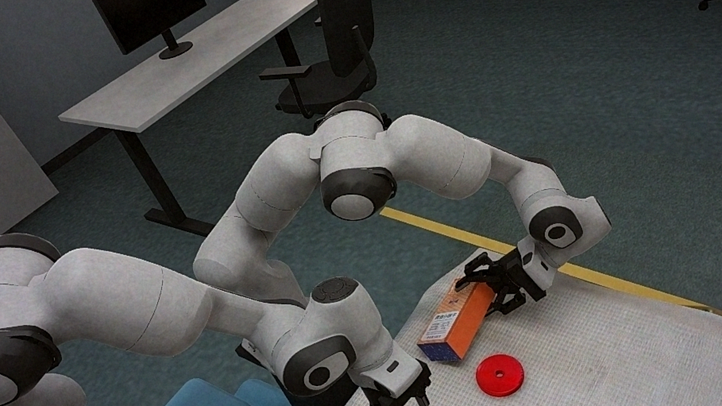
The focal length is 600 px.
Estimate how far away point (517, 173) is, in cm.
115.3
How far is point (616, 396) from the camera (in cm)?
108.9
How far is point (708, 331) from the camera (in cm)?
114.1
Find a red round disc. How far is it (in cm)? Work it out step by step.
Location: (511, 367)
Endpoints: (475, 375), (524, 375)
Apparent span = 524 - 475 = 49 px
Real span ≈ 9.4 cm
Distance from the camera = focal length × real span / apparent span = 600 × 9.4 / 49 = 115.1 cm
